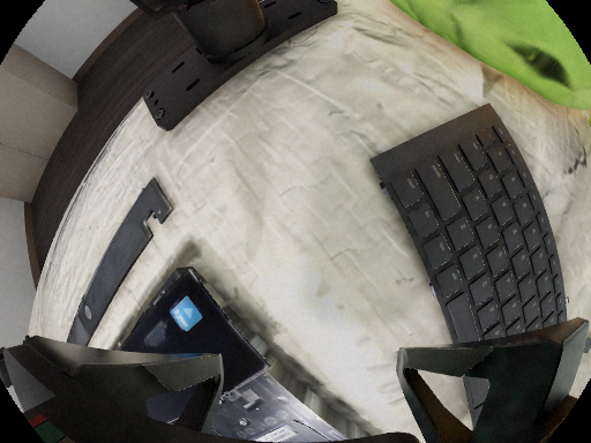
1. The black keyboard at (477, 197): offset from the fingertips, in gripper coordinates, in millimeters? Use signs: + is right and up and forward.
[+106, +84, +17]
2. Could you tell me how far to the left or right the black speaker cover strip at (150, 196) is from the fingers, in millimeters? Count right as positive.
-122
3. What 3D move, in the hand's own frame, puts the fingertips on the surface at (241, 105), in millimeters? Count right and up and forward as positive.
[-49, +162, +50]
